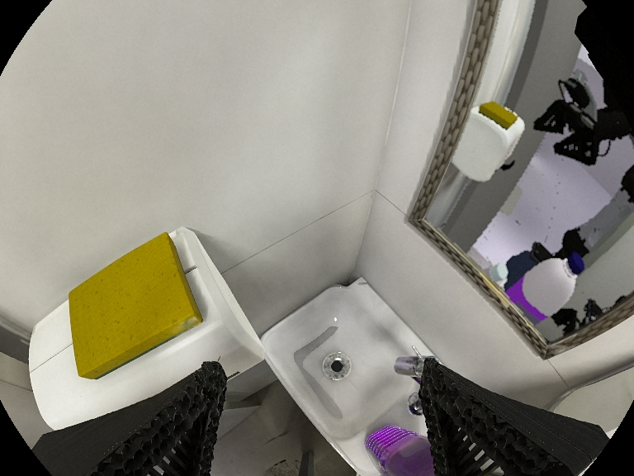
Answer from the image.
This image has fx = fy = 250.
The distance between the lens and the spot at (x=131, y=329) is 12 centimeters.
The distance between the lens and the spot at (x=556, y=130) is 12 centimeters.
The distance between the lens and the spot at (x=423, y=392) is 8 centimeters.
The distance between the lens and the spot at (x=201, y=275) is 16 centimeters.
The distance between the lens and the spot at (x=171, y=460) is 5 centimeters.
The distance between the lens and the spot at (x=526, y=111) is 14 centimeters.
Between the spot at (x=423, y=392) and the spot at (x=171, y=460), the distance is 10 centimeters.
